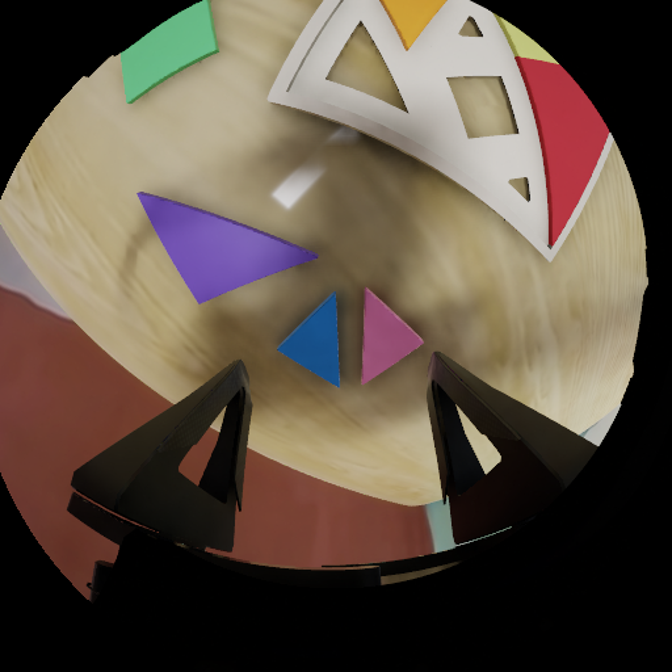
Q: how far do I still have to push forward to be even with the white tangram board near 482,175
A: 1.1 cm
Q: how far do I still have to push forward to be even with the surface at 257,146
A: 1.6 cm
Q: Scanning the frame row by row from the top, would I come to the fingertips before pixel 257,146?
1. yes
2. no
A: 2
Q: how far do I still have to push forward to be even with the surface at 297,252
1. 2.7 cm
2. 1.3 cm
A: 2
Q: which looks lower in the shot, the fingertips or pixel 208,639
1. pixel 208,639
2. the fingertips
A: 1
